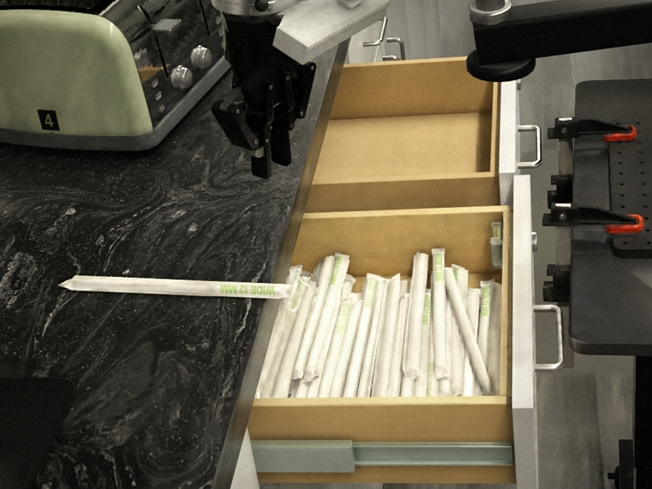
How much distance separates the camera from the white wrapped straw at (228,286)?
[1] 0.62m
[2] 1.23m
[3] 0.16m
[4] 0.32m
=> [2]
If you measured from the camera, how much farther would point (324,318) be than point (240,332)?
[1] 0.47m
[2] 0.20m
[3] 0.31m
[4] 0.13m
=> [2]
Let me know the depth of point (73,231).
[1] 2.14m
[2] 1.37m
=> [2]
